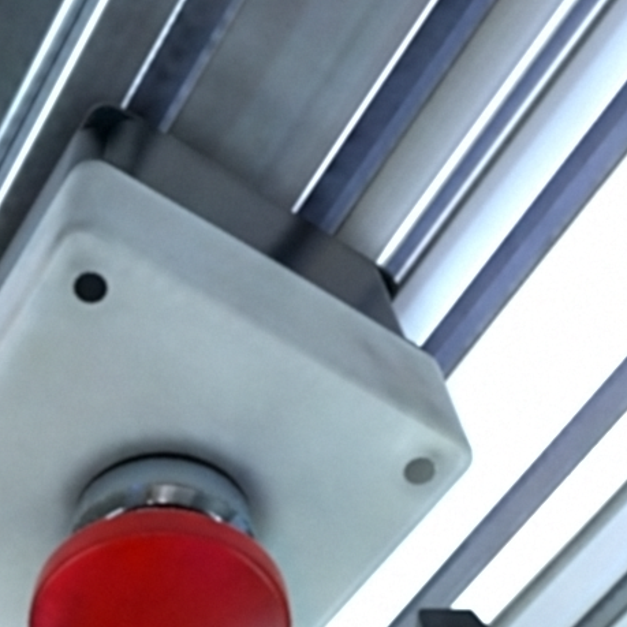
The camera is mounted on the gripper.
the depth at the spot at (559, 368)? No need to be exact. 24 cm.
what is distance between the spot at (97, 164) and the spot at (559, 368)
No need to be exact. 12 cm.
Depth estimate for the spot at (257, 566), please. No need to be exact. 13 cm.
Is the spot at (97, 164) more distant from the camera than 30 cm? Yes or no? No.
